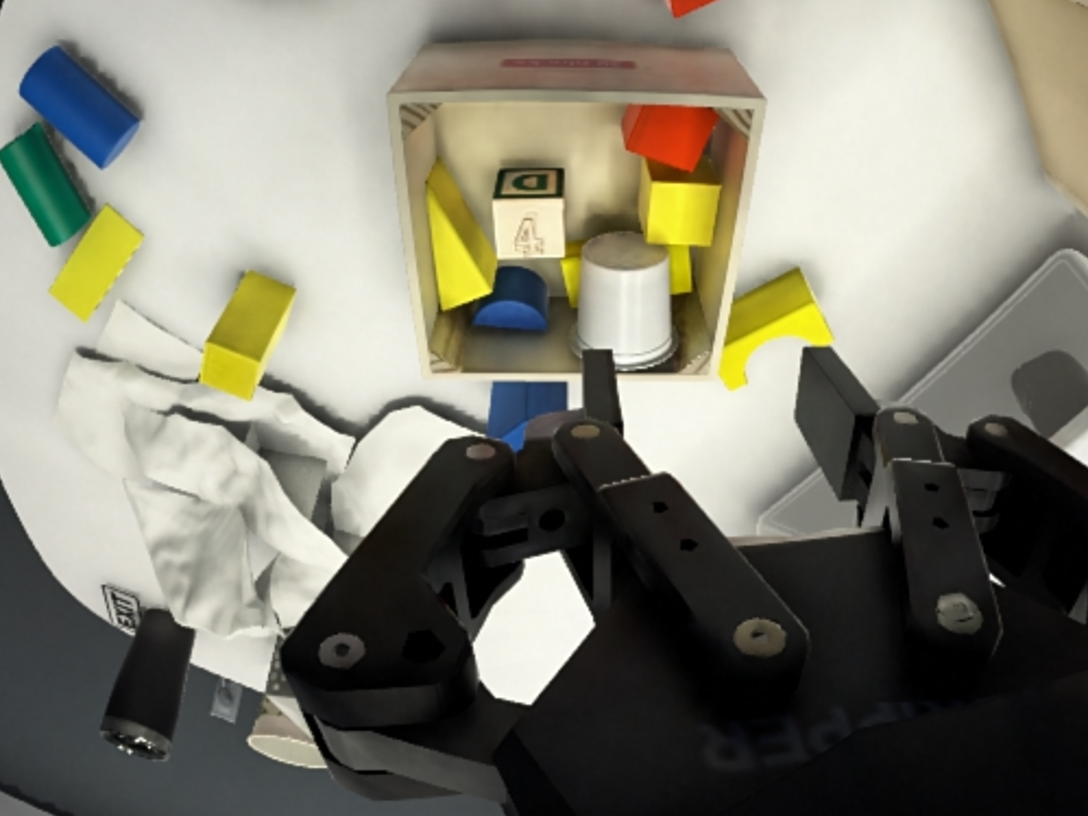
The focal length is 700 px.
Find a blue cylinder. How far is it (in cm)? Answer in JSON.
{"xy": [64, 101], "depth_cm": 23.4}
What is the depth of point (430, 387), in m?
0.39
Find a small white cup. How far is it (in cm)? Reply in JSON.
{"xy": [613, 319], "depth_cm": 29.1}
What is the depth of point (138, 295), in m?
0.34
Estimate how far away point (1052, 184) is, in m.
0.31
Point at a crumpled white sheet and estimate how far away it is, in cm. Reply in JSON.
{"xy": [210, 574], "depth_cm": 37.5}
